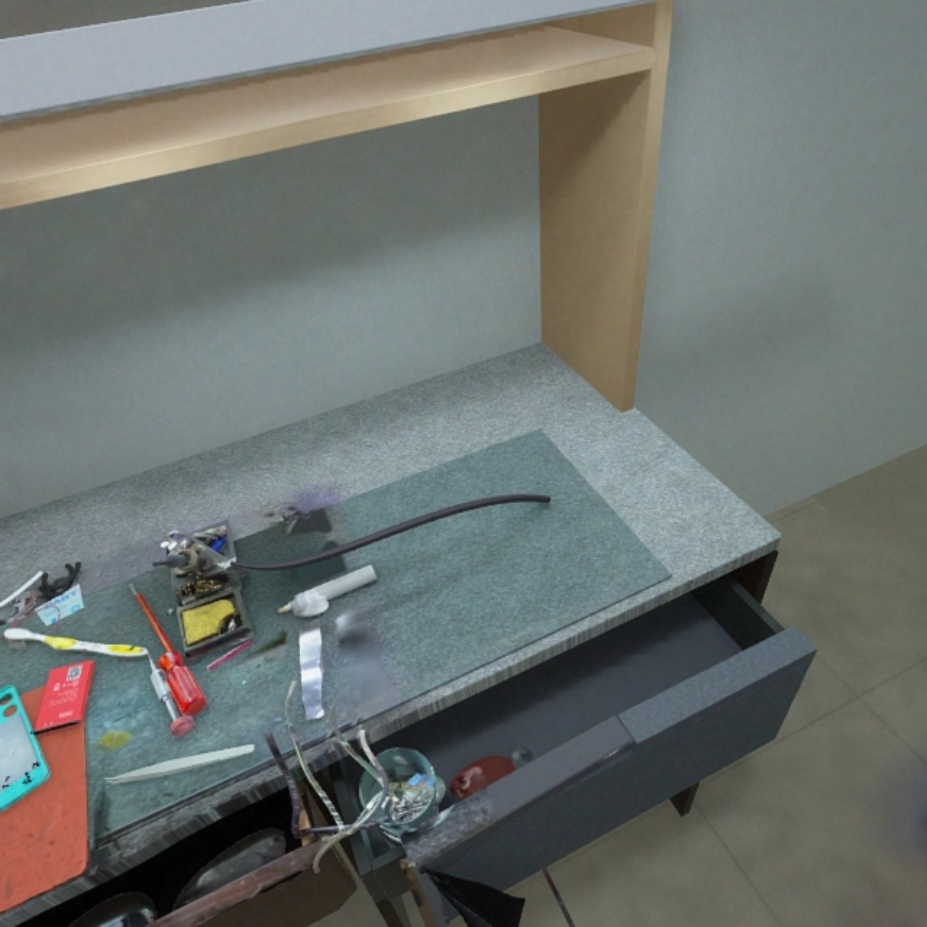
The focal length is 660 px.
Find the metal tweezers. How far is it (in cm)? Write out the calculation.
Location: (174, 768)
Endpoints: (111, 779), (253, 750)
Size in pixels = sqrt((253 - 111)^2 + (779 - 750)^2) = 145 px
True size ≈ 12.0 cm
Depth = focal length * true size / size in pixels = 660 * 12.0 / 145 = 54.6 cm
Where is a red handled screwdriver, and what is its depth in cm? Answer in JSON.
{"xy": [194, 703], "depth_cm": 60.7}
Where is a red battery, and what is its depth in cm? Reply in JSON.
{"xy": [70, 710], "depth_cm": 62.2}
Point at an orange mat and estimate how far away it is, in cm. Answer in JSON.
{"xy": [42, 829], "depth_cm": 54.8}
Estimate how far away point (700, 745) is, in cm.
70.5
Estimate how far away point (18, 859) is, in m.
0.531
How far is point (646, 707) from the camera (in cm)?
65.1
